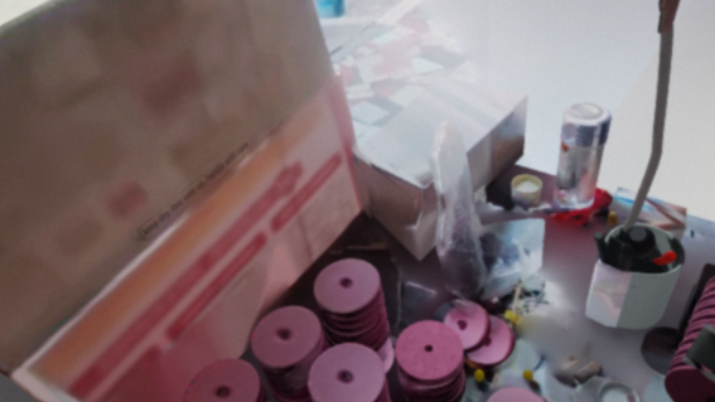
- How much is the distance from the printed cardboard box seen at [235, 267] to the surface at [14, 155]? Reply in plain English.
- The vector from the printed cardboard box seen at [235, 267] to the surface at [14, 155] has a length of 13.0 inches.
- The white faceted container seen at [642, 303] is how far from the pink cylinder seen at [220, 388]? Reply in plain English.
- The distance separating the pink cylinder seen at [220, 388] and the white faceted container seen at [642, 303] is roughly 22.5 inches.
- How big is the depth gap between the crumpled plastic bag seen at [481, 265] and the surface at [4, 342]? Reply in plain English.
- Relative to the camera, the crumpled plastic bag seen at [481, 265] is deeper than the surface at [4, 342] by 10.7 inches.
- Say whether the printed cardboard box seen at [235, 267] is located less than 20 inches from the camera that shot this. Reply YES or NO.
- NO
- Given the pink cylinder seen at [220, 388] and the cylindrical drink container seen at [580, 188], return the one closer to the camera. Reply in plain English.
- In the comparison between the pink cylinder seen at [220, 388] and the cylindrical drink container seen at [580, 188], the closer to the camera is the pink cylinder.
